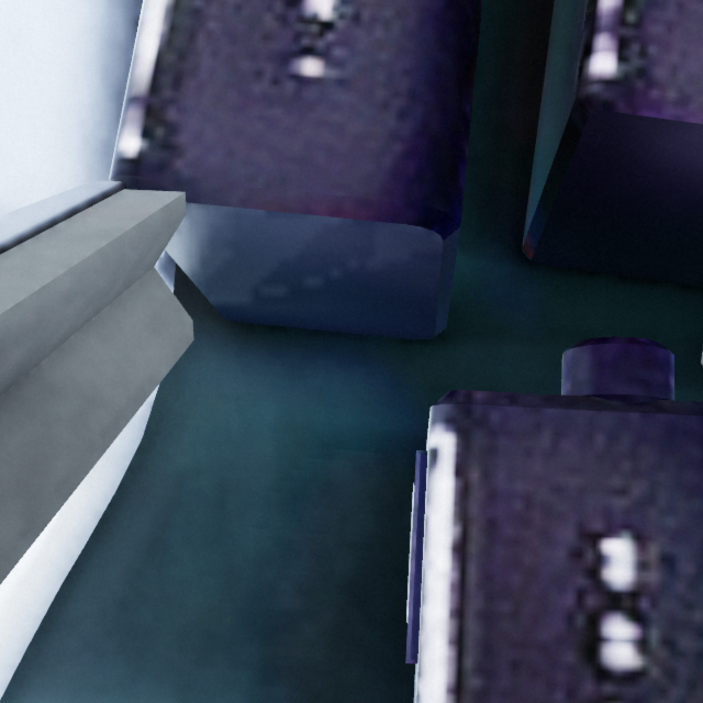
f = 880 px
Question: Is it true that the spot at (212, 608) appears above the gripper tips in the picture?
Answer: No.

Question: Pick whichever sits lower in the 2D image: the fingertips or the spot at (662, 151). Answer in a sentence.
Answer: The fingertips are lower in the 2D image.

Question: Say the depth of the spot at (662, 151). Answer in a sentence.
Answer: The spot at (662, 151) has a depth from the camera of 13.0 centimeters.

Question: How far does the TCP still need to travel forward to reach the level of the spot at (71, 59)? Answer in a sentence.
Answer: Along where the gripper points, the separation between its tips and the spot at (71, 59) is 1.9 centimeters.

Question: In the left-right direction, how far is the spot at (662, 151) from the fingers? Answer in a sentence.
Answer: The horizontal offset in the image from the tool tip to the spot at (662, 151) is 3.1 centimeters right.

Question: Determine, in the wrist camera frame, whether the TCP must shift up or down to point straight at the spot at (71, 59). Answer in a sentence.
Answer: In the wrist camera image, pointing straight at the spot at (71, 59) requires the gripper to move up.

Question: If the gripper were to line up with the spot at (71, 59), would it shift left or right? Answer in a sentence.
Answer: The spot at (71, 59) lies to the gripper's left.

